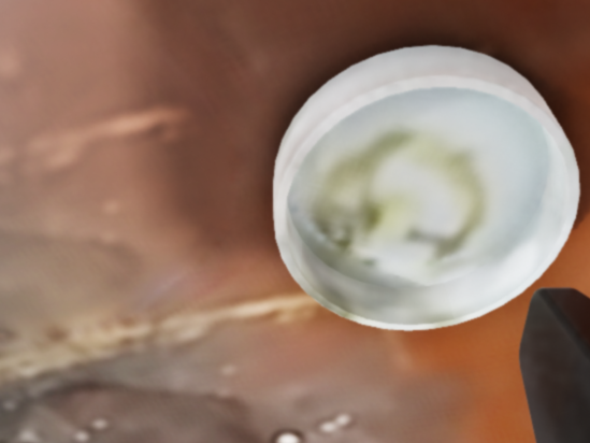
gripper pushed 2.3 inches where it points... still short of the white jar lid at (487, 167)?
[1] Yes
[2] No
2

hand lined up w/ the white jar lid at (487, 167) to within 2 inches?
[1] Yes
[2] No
1

